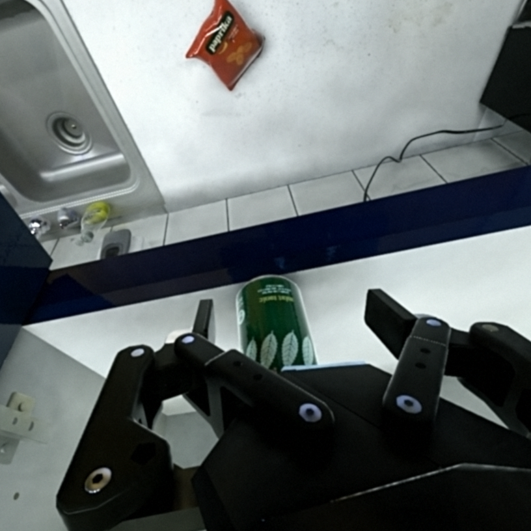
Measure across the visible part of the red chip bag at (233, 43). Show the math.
Real span ≈ 13.4 cm
Edge pixels: (203, 21), (255, 60)
Span in pixels = √((255 - 203)² + (60 - 21)²) = 65 px
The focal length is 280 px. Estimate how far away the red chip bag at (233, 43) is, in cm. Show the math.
Distance from the camera = focal length · real span / span in pixels = 280 · 13.4 / 65 = 57.7 cm
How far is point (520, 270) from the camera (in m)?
0.265
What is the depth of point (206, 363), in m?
0.096
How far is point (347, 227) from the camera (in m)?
0.261
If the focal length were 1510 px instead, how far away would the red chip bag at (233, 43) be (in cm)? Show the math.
Distance from the camera = focal length · real span / span in pixels = 1510 · 13.4 / 65 = 311.3 cm
